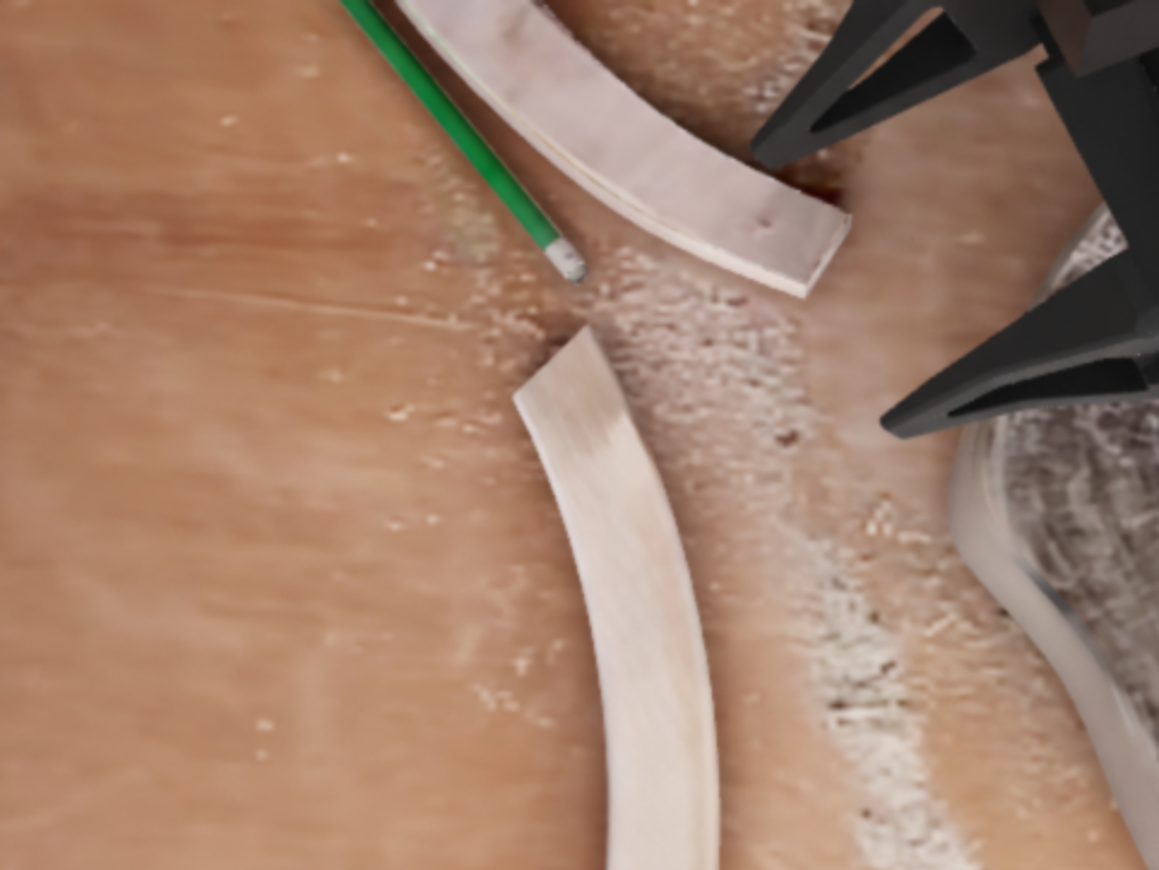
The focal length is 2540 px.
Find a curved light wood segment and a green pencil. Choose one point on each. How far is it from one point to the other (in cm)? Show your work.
Curved light wood segment: at (705, 195), depth ~ 80.0 cm
Green pencil: at (498, 181), depth ~ 81.2 cm
Offset across the image ~ 6.6 cm
Depth offset = 81.2 - 80.0 = 1.2 cm
Straight-line distance = sqrt(offset across the image**2 + depth offset**2) = sqrt(6.6**2 + 1.2**2) = 6.7 cm
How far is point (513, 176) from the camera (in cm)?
81.5
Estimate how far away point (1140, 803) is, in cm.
74.8
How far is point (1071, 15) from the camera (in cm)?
51.4
